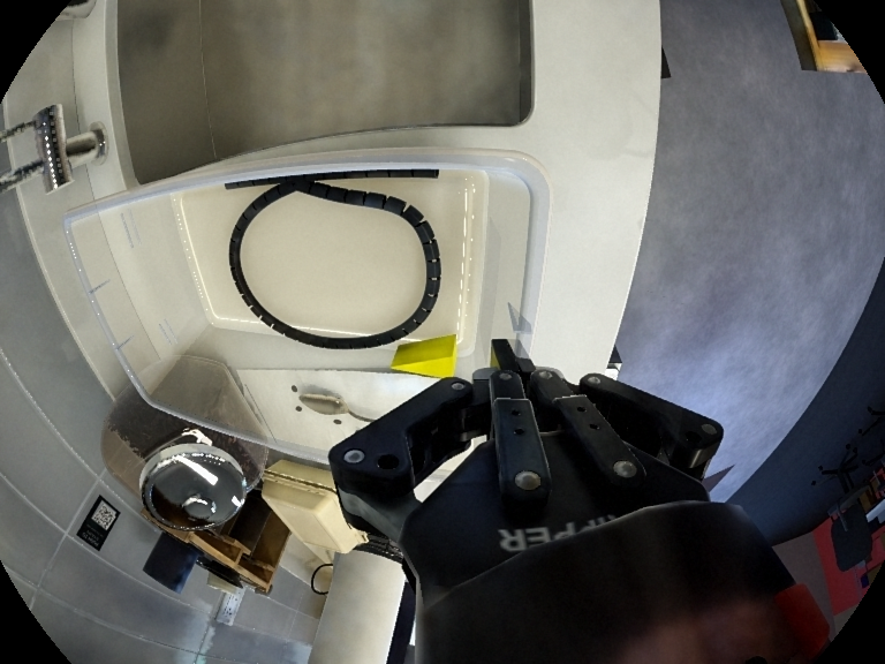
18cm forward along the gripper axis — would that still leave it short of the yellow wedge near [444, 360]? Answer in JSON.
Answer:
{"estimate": false}
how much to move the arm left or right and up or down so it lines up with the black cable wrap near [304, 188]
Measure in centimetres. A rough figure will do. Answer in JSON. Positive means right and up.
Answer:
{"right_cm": -12, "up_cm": 9}
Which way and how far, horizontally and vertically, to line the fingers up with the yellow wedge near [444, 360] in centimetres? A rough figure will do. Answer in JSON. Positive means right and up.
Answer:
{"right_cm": -3, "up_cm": -4}
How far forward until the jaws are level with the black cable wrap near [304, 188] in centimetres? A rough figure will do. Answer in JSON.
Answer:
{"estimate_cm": 8}
